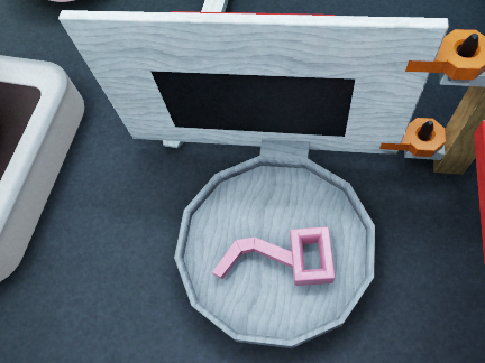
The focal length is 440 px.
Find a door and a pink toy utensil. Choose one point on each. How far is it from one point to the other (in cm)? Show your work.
Door: pixel (221, 91), depth: about 23.9 cm
Pink toy utensil: pixel (316, 276), depth: about 23.4 cm
Offset in the image plane: about 11.2 cm
Depth offset = 23.9 - 23.4 = 0.5 cm
Distance = sqrt(offset in the image plane^2 + depth offset^2) = sqrt(11.2^2 + 0.5^2) = 11.2 cm
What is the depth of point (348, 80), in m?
0.218
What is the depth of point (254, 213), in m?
0.265
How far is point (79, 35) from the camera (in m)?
0.213
